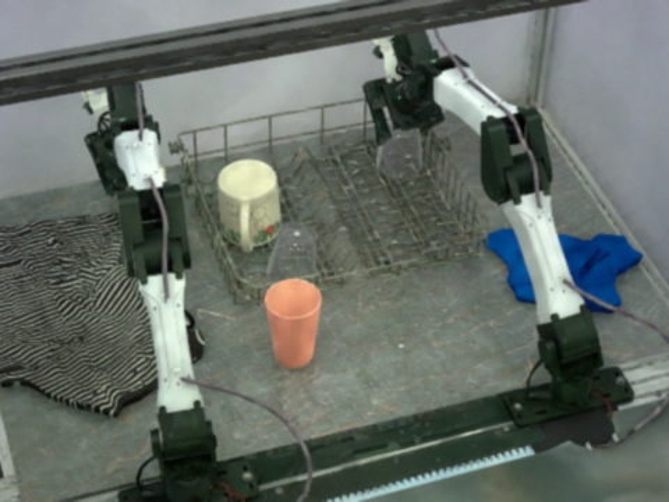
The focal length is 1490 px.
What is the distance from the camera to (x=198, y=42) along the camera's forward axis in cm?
135.5

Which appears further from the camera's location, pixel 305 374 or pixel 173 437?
pixel 305 374

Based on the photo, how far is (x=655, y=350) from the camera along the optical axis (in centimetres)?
244.1

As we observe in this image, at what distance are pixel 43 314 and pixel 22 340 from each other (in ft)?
0.224

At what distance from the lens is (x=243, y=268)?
2.549m

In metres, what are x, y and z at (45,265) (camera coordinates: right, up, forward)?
(-0.495, -0.025, 2.559)

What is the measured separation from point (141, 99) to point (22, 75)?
107.6 cm

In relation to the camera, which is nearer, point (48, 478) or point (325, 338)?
point (48, 478)

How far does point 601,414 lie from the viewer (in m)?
2.328

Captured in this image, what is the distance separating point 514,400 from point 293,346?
35.9cm

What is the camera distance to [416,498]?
220.2 centimetres

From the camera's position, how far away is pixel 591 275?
253.7 centimetres

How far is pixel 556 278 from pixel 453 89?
34.8cm

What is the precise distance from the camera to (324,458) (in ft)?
7.408

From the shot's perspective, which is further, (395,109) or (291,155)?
(291,155)

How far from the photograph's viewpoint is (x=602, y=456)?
7.434 feet

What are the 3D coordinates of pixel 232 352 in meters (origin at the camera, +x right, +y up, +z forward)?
(-0.166, -0.164, 2.424)

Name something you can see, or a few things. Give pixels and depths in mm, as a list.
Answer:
- grey wire dish rack (335, 282): 2479 mm
- white mug (248, 201): 2518 mm
- orange plastic cup (294, 329): 2320 mm
